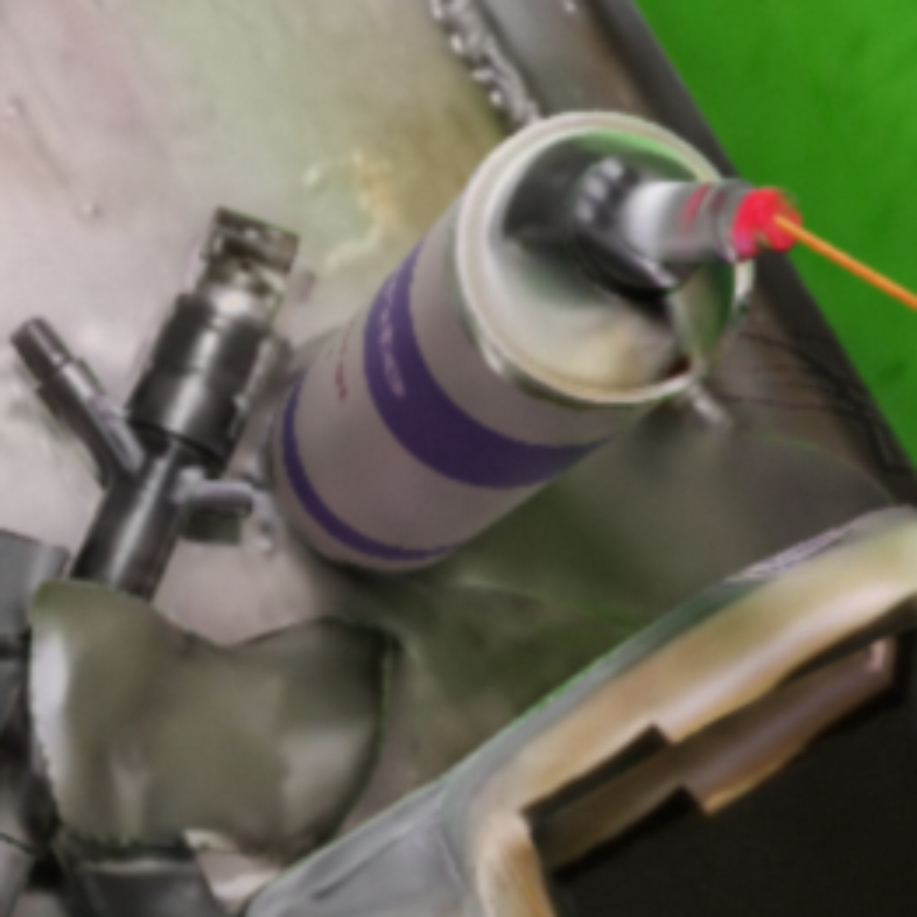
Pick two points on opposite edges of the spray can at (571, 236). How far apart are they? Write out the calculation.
Real span ≈ 6.9 cm
Edge pixels: (531, 126), (638, 419)
Span in the image = √((638 - 531)² + (419 - 126)²) = 312 px
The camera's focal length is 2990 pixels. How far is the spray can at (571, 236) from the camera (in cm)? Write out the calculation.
Distance = focal length × real span / span in the image = 2990 × 6.9 / 312 = 66.1 cm
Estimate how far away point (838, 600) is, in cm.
73.6
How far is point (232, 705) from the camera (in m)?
0.798
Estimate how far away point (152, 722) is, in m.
0.792
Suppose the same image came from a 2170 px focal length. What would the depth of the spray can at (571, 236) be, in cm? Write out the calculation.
Distance = focal length × real span / span in the image = 2170 × 6.9 / 312 = 48.0 cm
